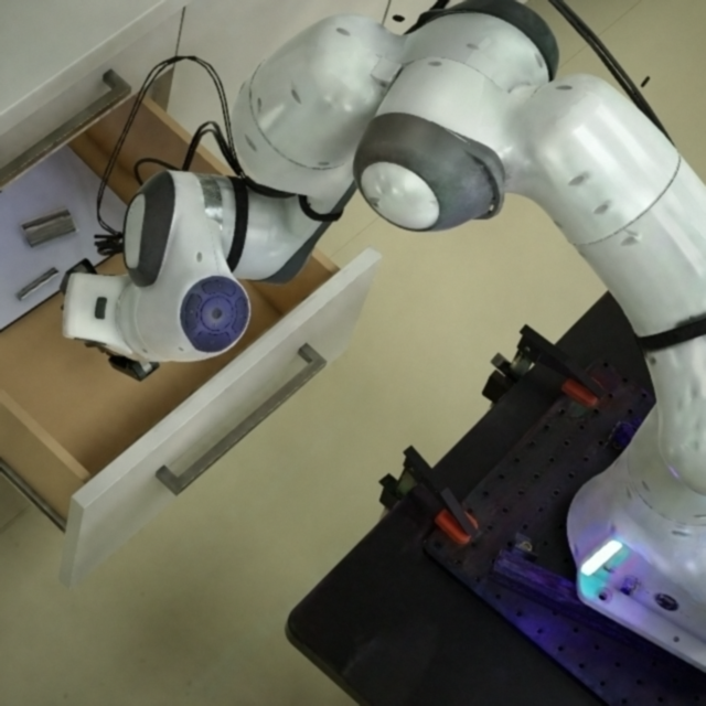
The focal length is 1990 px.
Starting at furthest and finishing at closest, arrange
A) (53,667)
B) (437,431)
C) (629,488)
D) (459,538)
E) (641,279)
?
(437,431) → (53,667) → (459,538) → (629,488) → (641,279)

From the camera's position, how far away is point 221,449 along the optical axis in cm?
213.0

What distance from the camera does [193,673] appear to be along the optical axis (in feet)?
8.524

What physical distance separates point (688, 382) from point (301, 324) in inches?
26.69

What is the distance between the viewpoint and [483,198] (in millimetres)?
1516

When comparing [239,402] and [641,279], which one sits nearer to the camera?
[641,279]

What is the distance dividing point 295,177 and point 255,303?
27.43 inches

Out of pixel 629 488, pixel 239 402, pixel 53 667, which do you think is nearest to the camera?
pixel 629 488

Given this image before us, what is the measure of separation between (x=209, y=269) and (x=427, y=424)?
108.0 cm

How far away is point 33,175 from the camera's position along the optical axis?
2.373 metres

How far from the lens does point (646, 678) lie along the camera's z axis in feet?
6.137

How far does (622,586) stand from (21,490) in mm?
700

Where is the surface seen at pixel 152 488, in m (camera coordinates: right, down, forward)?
(-0.216, 0.146, 2.141)

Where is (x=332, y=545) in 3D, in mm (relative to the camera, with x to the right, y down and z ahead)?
(-28, 264, 2727)

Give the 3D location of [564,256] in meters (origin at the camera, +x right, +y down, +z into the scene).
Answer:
(0.323, -0.148, 3.040)

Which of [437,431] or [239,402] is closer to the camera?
[239,402]

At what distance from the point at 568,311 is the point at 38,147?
113.2 cm

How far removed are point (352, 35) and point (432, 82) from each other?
8.9cm

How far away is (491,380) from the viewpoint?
2.085 meters

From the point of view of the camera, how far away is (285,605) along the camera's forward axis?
2.670 m

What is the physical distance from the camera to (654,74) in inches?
128.11

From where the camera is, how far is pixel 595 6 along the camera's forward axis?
3.302 m
